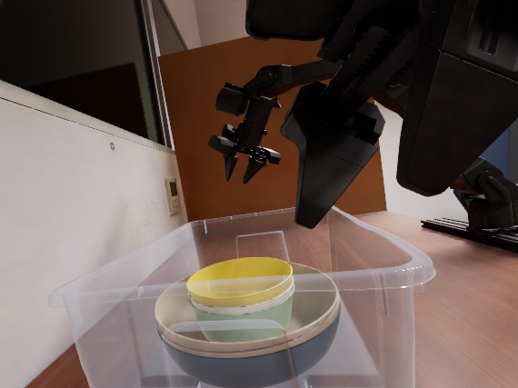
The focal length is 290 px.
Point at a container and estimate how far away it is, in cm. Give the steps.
Position in the image: (245, 372)
Endpoints: (68, 318), (415, 338)
Apparent size = √((415 - 68)² + (338 - 318)²) = 348 px
True size ≈ 23.6 cm
Depth = focal length · true size / apparent size = 290 · 23.6 / 348 = 19.7 cm
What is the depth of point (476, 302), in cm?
36.7
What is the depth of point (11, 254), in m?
0.349
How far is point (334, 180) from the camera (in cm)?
17.3
